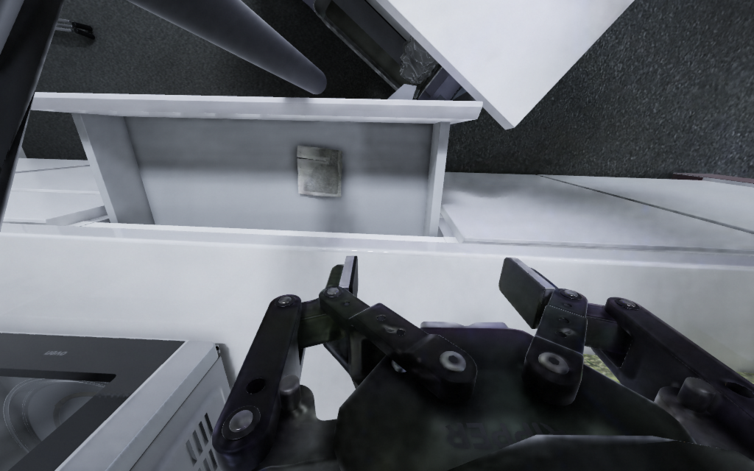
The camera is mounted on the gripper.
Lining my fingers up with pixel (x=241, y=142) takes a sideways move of 26.3 cm to the left.
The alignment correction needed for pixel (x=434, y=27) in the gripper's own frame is 4.4 cm to the right and 21.3 cm up.
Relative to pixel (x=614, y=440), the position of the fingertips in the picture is higher.
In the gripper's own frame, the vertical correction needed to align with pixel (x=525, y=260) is 5.1 cm down.
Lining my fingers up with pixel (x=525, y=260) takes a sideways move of 13.5 cm to the right.
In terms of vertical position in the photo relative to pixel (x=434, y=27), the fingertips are further down.
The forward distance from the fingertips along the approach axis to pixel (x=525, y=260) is 11.0 cm.
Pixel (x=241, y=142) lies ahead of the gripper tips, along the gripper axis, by 32.4 cm.
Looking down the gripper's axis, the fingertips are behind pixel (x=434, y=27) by 25.4 cm.
